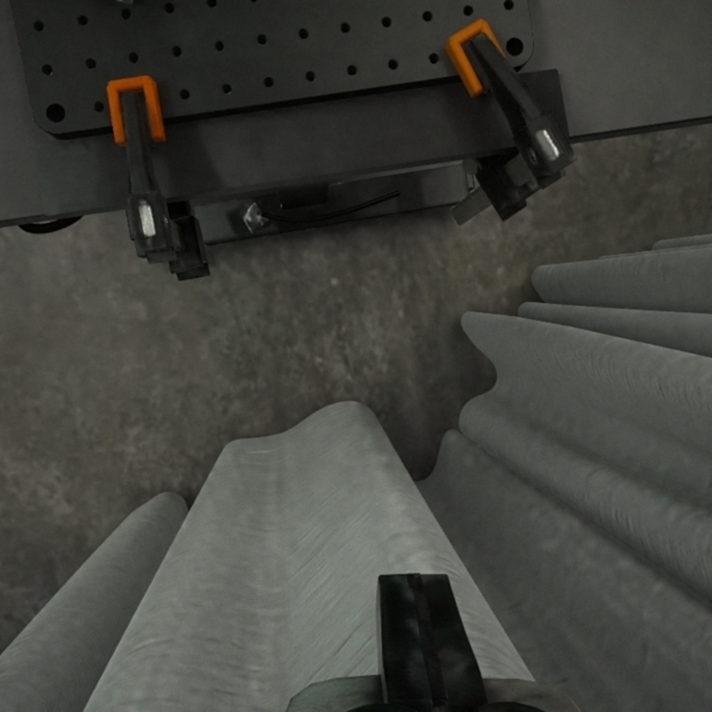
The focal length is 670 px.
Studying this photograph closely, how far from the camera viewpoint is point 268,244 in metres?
1.269

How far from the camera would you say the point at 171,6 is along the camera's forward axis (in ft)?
1.309

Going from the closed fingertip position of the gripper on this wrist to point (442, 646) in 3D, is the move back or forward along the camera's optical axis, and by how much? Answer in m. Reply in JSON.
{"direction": "back", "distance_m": 0.025}

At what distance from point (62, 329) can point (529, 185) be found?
1039 mm

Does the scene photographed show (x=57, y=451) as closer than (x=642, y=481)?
No

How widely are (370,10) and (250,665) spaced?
0.453 m

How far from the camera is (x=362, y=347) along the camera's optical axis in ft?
4.230

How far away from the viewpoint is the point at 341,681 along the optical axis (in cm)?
8.6

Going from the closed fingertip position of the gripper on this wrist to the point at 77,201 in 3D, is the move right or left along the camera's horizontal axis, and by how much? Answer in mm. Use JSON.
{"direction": "left", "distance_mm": 181}

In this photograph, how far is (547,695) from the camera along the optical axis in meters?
0.082

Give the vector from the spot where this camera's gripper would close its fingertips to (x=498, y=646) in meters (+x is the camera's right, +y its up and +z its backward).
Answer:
(0.067, -0.109, -0.244)

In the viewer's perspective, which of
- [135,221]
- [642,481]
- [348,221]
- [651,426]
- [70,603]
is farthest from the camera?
[348,221]

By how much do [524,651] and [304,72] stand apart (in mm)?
545

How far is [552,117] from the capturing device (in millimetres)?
383

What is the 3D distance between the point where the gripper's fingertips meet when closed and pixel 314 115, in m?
0.363

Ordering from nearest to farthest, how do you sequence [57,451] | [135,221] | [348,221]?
[135,221] < [348,221] < [57,451]

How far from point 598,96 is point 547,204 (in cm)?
89.8

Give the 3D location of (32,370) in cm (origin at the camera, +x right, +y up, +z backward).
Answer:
(-61.1, -2.7, -125.7)

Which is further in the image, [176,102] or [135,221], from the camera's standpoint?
[176,102]

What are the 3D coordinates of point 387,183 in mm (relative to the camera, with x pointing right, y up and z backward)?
(54, 303, -1165)

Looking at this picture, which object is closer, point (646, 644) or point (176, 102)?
point (176, 102)

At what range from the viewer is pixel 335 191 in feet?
3.807

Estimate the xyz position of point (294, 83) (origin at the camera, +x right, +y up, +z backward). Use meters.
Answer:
(-0.037, 0.165, -0.403)

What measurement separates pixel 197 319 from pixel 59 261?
27.7cm

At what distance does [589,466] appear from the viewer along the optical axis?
69.7 cm

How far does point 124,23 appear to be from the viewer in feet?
1.291

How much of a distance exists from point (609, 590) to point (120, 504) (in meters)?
0.984
